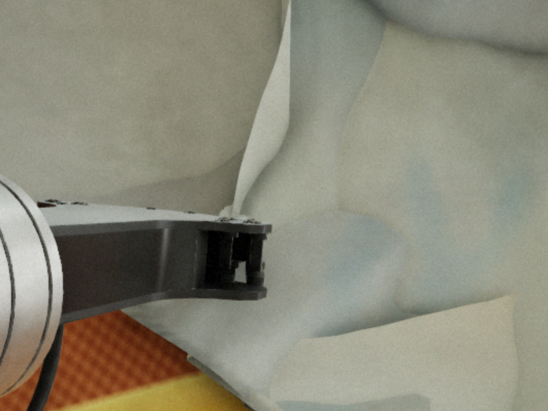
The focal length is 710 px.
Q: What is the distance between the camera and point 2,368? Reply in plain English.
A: Along the camera's viewing axis, point 2,368 is 0.156 meters out.
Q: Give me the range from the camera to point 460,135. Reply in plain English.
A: Point 460,135 lies at roughly 0.343 meters from the camera.
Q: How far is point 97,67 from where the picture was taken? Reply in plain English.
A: Along the camera's viewing axis, point 97,67 is 0.371 meters out.
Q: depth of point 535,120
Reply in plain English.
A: Point 535,120 lies at roughly 0.332 meters from the camera.
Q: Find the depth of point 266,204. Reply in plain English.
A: Point 266,204 is at a depth of 0.330 meters.
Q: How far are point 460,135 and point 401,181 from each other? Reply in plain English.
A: Point 460,135 and point 401,181 sit about 0.040 meters from each other.
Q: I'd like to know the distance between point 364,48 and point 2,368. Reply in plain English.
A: The straight-line distance between point 364,48 and point 2,368 is 0.265 meters.
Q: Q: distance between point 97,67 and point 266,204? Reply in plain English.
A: The 3D distance between point 97,67 and point 266,204 comes to 0.119 meters.
